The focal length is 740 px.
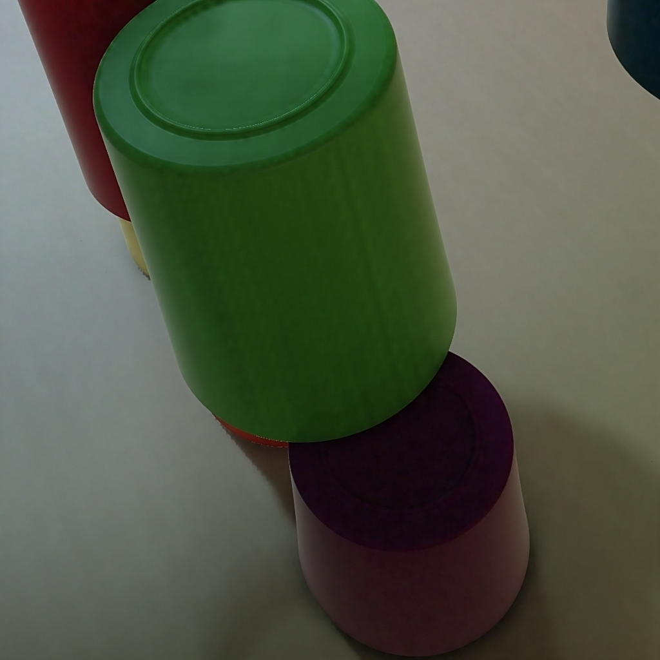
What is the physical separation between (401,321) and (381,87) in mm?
53

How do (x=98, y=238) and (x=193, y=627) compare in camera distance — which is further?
(x=98, y=238)

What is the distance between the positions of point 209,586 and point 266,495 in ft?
0.115

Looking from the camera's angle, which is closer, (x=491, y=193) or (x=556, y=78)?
(x=491, y=193)

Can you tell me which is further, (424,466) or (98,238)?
(98,238)

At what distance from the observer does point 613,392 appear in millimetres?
261

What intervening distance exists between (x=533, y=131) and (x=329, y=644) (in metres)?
0.228

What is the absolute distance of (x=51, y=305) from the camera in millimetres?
314

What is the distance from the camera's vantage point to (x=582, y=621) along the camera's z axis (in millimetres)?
224

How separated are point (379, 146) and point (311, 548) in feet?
0.376

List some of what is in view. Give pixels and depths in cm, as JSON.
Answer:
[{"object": "purple plastic cup", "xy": [407, 539], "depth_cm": 16.2}, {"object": "green plastic cup", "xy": [245, 203], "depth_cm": 11.8}]

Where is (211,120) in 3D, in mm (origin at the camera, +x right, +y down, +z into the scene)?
(-19, -34, 121)

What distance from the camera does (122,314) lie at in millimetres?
306

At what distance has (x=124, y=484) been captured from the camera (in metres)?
0.267

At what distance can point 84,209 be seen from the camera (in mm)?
340

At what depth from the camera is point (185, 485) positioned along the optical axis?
264 millimetres

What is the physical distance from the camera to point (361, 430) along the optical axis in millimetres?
175

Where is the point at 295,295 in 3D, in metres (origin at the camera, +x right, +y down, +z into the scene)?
(-0.006, -0.006, 0.136)
